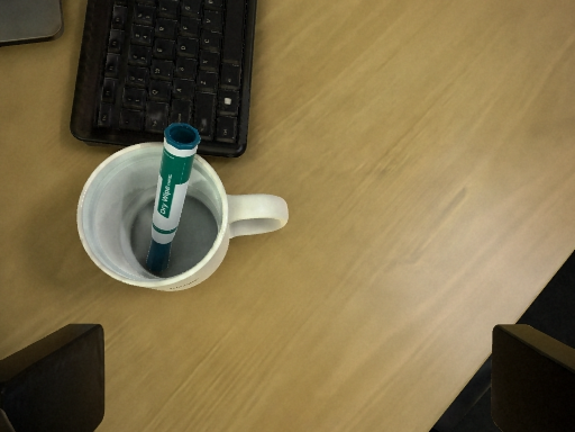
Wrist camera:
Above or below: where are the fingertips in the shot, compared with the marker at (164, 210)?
below

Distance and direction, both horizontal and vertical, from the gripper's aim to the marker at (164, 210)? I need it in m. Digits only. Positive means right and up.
-0.081, +0.034

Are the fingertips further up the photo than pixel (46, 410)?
yes

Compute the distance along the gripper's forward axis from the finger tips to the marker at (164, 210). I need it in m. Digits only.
0.187

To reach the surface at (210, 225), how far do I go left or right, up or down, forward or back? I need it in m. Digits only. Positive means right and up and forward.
-0.063, +0.022, +0.258

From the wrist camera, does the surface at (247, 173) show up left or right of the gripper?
left

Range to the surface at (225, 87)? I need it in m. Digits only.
0.402

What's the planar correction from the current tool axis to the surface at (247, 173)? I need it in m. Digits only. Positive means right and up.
-0.037, +0.065

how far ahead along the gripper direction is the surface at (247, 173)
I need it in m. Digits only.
0.292

